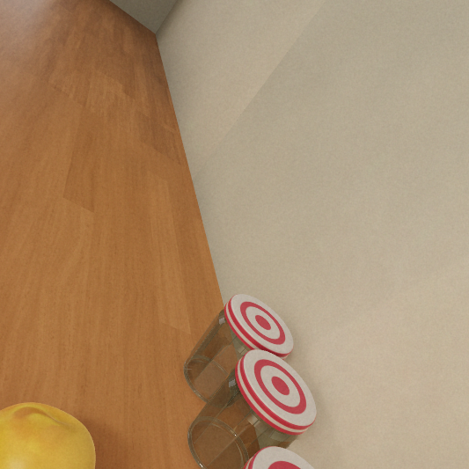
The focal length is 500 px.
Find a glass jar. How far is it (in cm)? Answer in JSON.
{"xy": [242, 405], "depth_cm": 44.6}
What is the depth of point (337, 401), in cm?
49.4
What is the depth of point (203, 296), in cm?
73.5
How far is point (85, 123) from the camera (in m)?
0.96
